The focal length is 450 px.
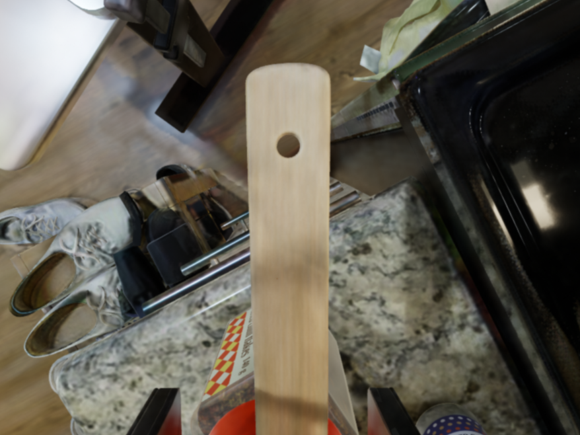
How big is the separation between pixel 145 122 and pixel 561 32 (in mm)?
1031

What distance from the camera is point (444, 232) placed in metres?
0.29

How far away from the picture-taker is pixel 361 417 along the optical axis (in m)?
0.31

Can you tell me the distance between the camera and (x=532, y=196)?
0.764ft

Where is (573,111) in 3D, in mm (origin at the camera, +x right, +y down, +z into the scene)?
(141, -53, 227)

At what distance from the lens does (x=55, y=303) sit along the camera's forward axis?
2.338 feet

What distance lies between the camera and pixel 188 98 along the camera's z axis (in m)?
0.99

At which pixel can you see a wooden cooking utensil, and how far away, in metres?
[297,225], 0.133 metres

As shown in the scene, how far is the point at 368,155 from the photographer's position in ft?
1.46

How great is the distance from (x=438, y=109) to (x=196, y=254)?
460 millimetres

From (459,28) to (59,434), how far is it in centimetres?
139.4

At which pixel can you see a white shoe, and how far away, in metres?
[100, 310], 0.632 metres

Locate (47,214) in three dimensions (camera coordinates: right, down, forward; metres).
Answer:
(-0.592, -0.007, 1.076)

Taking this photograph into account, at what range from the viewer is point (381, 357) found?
0.30 meters

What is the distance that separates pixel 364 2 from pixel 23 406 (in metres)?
1.38

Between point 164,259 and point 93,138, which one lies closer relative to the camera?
point 164,259

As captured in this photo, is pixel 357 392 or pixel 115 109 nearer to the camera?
pixel 357 392

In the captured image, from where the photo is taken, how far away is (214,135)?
111.4cm

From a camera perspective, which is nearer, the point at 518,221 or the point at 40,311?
the point at 518,221
